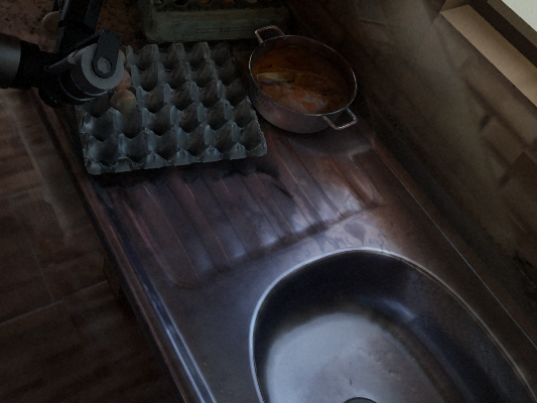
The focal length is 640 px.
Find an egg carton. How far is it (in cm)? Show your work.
Position in the image: (218, 10)
Opposite edges: (139, 17), (287, 9)
Size in the image = sqrt((287 - 139)^2 + (17 - 9)^2) = 148 px
Physical size: about 29.3 cm
Depth = focal length * physical size / size in the image = 640 * 29.3 / 148 = 126.7 cm
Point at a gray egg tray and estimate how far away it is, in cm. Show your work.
Position in the image: (213, 112)
Opposite edges: (75, 113), (248, 94)
Size in the image = sqrt((248 - 75)^2 + (113 - 94)^2) = 174 px
Physical size: about 30.7 cm
Depth = focal length * physical size / size in the image = 640 * 30.7 / 174 = 112.9 cm
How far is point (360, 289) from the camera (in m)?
1.081
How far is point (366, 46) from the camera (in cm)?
116.8
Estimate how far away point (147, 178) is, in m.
1.029
